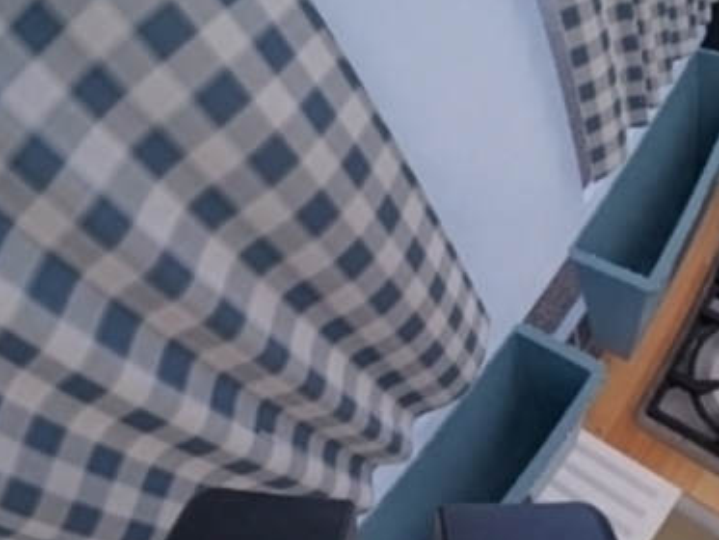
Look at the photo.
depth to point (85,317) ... 8.5 centimeters
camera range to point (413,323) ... 14.4 centimeters
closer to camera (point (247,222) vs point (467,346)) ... point (247,222)
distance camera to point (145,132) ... 8.3 centimeters
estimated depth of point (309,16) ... 9.6 centimeters
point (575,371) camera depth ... 20.6 centimeters
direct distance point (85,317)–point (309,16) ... 8.0 centimeters
